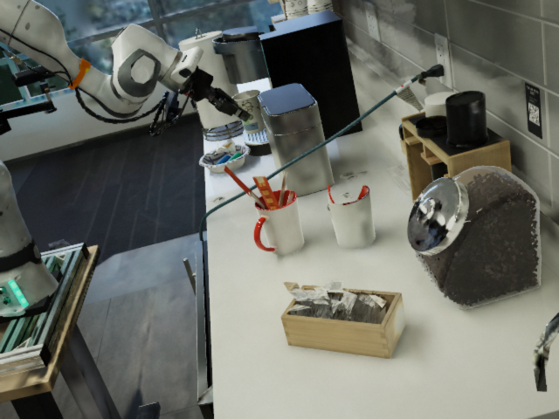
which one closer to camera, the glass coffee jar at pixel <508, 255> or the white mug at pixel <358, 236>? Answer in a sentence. Comparing the glass coffee jar at pixel <508, 255> with the white mug at pixel <358, 236>, the nearer to the camera is the glass coffee jar.
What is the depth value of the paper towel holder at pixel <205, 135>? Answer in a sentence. From where the picture was taken, the paper towel holder at pixel <205, 135> is about 2.11 meters away.
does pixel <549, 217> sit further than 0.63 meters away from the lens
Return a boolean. True
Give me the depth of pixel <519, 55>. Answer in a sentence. The estimated depth of pixel <519, 55> from the camera is 1.02 meters.
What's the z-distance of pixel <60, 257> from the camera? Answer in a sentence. Seen from the camera, pixel <60, 257> lies at a depth of 1.78 meters.
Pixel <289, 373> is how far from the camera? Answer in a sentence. Relative to the camera, pixel <289, 373> sits at a depth of 0.99 meters.
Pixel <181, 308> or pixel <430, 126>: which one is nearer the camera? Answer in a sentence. Between pixel <430, 126> and pixel <181, 308>, the nearer to the camera turns out to be pixel <430, 126>.
